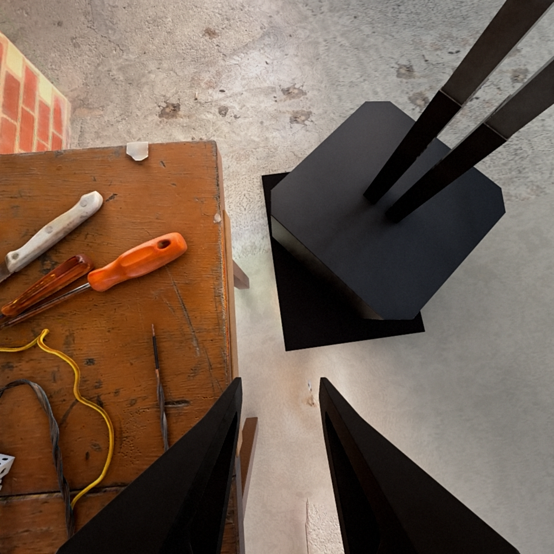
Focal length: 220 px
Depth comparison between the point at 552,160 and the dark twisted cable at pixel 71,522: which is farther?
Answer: the point at 552,160
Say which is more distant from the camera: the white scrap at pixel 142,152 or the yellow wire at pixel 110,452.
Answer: the white scrap
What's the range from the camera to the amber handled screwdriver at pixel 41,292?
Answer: around 0.211 m
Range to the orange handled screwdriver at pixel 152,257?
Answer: around 0.206 m
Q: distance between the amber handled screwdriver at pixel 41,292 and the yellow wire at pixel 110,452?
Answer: around 0.162 m
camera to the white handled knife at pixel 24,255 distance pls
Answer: around 0.221 m
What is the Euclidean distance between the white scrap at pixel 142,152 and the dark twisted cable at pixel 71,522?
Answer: around 0.353 m
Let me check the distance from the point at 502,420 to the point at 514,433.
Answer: around 0.057 m
